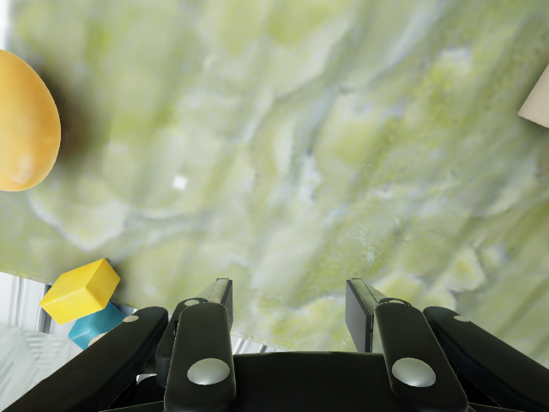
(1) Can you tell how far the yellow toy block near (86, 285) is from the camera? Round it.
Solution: 22 centimeters.
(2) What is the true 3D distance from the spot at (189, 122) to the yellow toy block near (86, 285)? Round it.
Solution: 11 centimeters.
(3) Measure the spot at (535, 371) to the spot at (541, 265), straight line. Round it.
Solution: 22 centimeters.
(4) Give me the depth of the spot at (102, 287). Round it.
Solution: 24 centimeters.
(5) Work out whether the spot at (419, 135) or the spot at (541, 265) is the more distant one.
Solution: The spot at (541, 265).
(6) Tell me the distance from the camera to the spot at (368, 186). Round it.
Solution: 23 centimeters.
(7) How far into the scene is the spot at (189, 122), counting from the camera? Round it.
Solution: 21 centimeters.
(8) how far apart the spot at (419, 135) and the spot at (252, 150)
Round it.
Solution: 10 centimeters.
